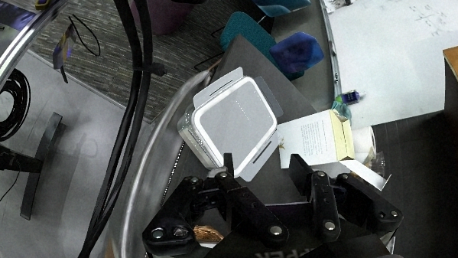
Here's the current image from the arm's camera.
Operator question: is the white open cardboard box located at (311,131) on the right of the gripper?
yes

I need the distance between the fingertips and the container lid. In mm, please.
162 millimetres

How close are the fingertips to the point at (297,126), distance-wise, in mm?
307 millimetres

Relative to my fingertips, how far to the side is the point at (211,142), in mm?
left by 52 millimetres

Am I supposed to move up or down in my camera frame to point at the point at (157,198)?
down

Tell me whether the point at (157,198) sits left of the fingers.
yes

